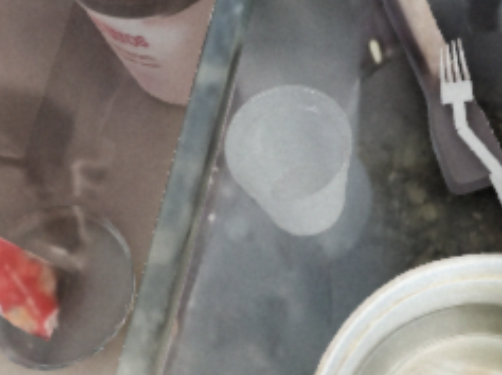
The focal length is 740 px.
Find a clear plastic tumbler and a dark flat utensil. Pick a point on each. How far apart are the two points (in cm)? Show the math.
Clear plastic tumbler: pixel (301, 136), depth: about 46.5 cm
Dark flat utensil: pixel (460, 181), depth: about 46.1 cm
Gap across the image: about 10.3 cm
Depth gap = 46.5 - 46.1 = 0.4 cm
Straight-line distance = sqrt(gap across the image^2 + depth gap^2) = sqrt(10.3^2 + 0.4^2) = 10.3 cm
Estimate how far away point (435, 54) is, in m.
0.49
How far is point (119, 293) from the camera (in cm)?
133.0
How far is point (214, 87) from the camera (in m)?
0.51
